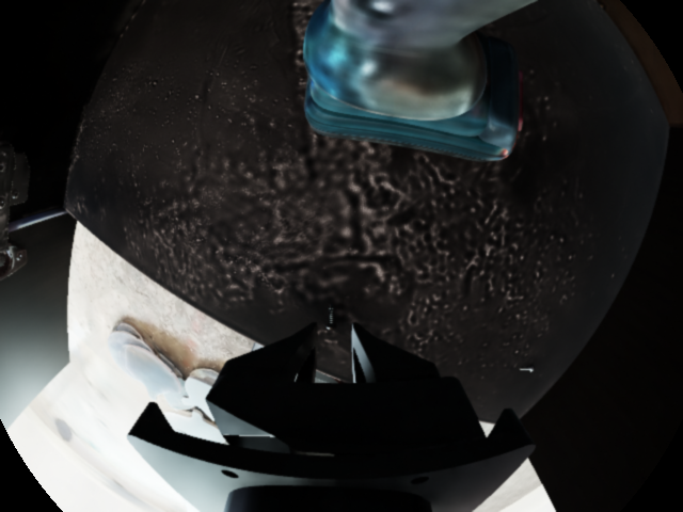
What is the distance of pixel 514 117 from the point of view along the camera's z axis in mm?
81

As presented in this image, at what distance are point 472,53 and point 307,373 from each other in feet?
0.496

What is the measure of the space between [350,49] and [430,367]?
9.7 cm

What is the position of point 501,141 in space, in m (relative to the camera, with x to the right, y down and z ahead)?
(0.070, -0.051, 0.092)

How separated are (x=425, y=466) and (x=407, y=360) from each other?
0.038 m

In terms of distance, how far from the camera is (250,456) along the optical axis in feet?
0.133

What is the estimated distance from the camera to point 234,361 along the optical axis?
0.070 meters

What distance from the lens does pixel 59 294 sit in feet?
0.518

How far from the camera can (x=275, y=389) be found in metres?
0.060

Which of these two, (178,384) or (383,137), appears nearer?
(383,137)

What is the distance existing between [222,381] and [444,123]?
0.117m

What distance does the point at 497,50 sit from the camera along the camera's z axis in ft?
0.236

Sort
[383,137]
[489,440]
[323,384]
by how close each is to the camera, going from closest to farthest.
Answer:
[489,440] → [323,384] → [383,137]

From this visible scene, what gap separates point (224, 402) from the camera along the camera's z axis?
55 millimetres

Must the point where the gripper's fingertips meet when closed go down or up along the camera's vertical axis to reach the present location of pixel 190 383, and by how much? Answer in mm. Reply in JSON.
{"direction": "down", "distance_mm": 520}

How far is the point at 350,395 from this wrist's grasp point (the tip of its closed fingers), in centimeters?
8.5

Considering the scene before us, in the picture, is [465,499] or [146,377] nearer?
[465,499]

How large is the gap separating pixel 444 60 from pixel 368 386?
9.7 centimetres

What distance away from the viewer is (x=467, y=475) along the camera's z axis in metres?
0.039

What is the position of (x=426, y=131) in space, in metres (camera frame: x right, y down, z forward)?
(0.036, -0.052, 0.097)

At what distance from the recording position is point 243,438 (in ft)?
0.215

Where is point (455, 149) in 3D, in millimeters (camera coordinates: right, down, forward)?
(53, -50, 108)

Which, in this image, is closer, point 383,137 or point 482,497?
point 482,497

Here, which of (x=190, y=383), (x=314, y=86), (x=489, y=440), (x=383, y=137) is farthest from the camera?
(x=190, y=383)

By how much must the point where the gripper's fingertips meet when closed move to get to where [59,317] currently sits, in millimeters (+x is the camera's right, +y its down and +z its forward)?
(-322, 28, 23)

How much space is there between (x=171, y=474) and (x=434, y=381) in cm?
7.9

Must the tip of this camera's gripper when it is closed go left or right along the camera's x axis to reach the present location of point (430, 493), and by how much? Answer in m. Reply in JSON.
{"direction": "right", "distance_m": 0.025}
